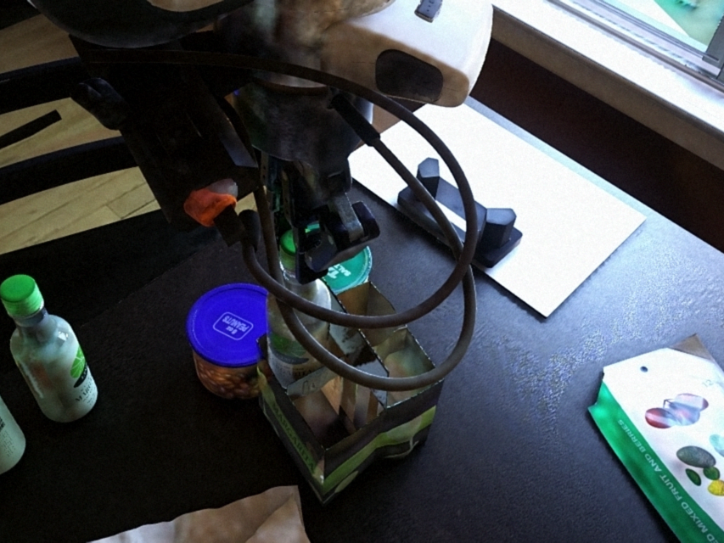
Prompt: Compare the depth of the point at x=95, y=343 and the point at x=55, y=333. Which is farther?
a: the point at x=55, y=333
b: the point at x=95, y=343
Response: b

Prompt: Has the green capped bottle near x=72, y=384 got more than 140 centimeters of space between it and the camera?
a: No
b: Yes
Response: a

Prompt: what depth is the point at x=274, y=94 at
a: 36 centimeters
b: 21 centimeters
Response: a

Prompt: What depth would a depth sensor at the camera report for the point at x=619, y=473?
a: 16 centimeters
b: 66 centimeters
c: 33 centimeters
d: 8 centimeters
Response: b

